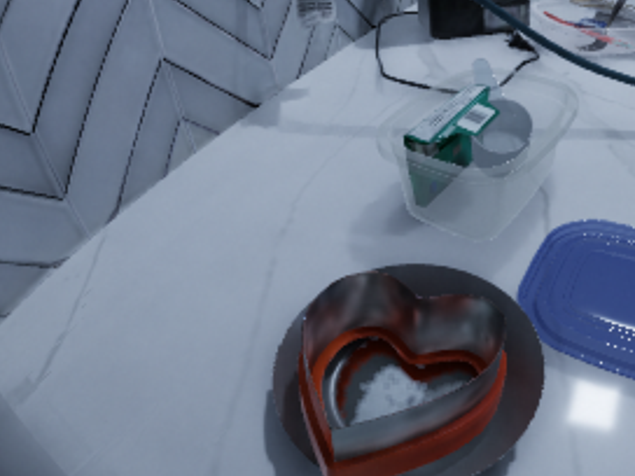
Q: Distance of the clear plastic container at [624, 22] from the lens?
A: About 52.4 centimeters
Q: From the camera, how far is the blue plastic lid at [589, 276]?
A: About 24.4 centimeters
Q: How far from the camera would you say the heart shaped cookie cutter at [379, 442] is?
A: About 16.4 centimeters
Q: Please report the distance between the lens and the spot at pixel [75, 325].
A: About 31.9 centimeters
